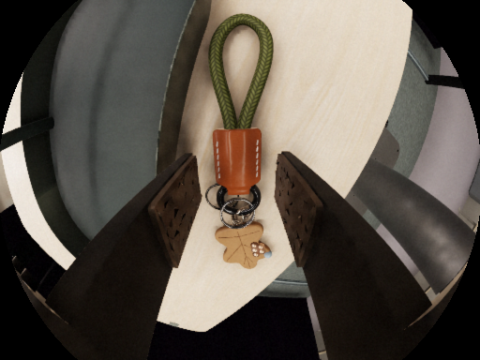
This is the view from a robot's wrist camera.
[request] How much lateral travel brings the tool tip in line with the point at (203, 282)?
[reply] left: 0.038 m
[request] Tell me whether the hand should shift up or down, as the wrist camera sees it, to point at the point at (321, 37).
[reply] up
[request] Left/right offset of the point at (321, 37) with respect to the end effector?
[reply] right: 0.049 m
